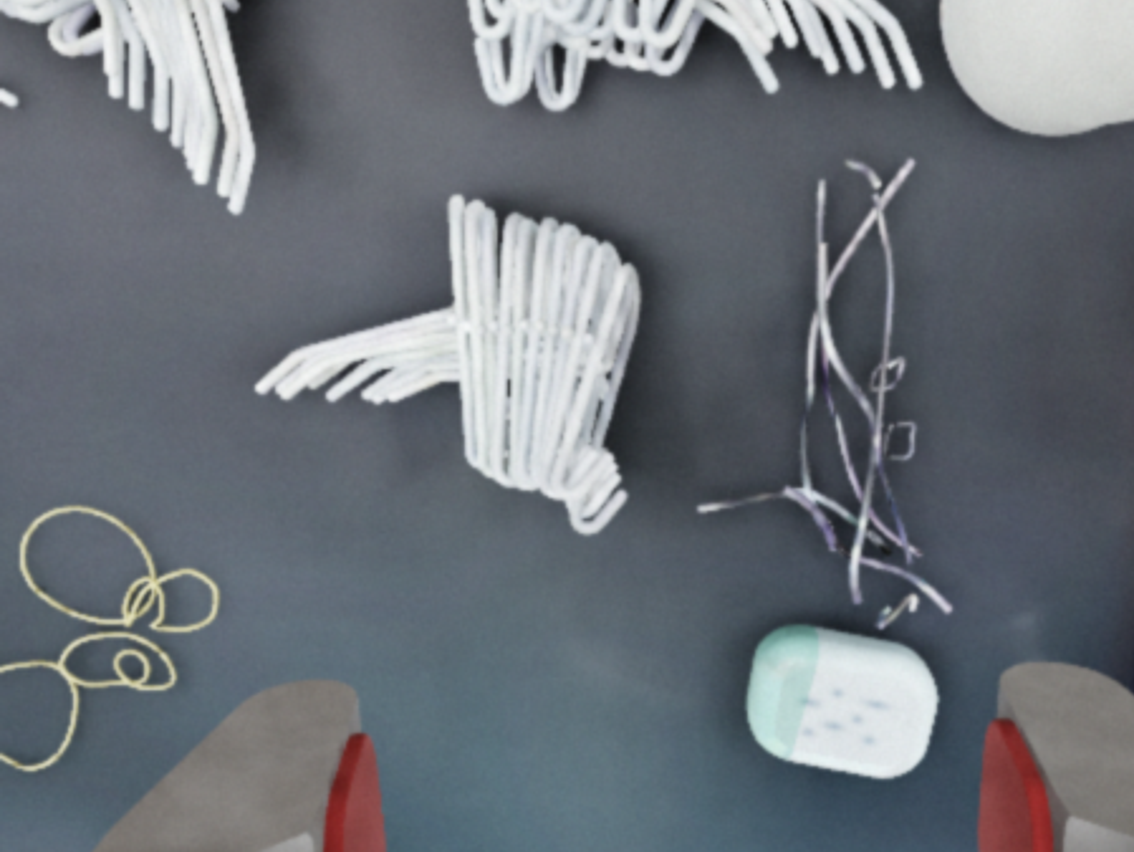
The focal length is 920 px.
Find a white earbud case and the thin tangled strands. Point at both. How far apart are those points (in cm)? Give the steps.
White earbud case: pixel (796, 709), depth ~ 29.5 cm
Thin tangled strands: pixel (809, 494), depth ~ 29.1 cm
Difference across the image ~ 6.9 cm
Depth difference = 29.5 - 29.1 = 0.4 cm
Straight-line distance = sqrt(difference across the image**2 + depth difference**2) = sqrt(6.9**2 + 0.4**2) = 6.9 cm
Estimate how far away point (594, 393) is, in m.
0.27
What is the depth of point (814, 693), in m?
0.29
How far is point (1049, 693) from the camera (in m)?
0.15
